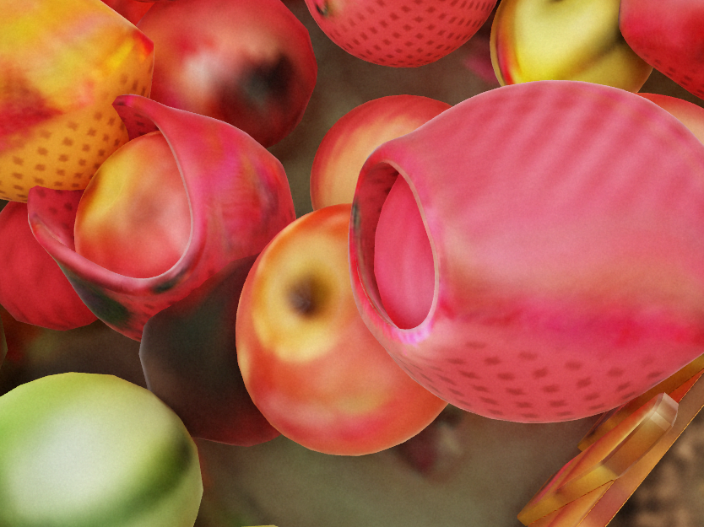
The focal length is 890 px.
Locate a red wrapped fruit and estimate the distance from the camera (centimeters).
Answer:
(559, 279), 18.2 centimeters

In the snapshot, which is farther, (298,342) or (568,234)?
(298,342)

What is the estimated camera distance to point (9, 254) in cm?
32.8

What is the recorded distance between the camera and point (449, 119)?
209mm

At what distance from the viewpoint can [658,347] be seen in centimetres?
19.1

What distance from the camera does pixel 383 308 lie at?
21.8 cm

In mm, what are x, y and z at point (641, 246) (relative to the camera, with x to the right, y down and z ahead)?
(60, -4, 184)

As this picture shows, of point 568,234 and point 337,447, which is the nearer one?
point 568,234

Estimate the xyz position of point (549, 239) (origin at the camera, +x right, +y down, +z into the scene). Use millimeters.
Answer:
(41, -5, 183)

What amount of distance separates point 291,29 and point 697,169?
192 millimetres

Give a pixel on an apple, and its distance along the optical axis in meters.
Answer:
(119, 233), 0.288 meters

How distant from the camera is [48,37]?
284 mm

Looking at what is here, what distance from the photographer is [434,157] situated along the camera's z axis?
0.195m

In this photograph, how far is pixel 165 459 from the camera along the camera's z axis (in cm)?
26.2

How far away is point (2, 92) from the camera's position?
28.5cm

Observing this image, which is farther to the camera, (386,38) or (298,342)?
(386,38)

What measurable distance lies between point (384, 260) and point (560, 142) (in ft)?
0.161

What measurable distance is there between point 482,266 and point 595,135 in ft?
0.135

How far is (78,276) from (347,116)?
10.8 cm
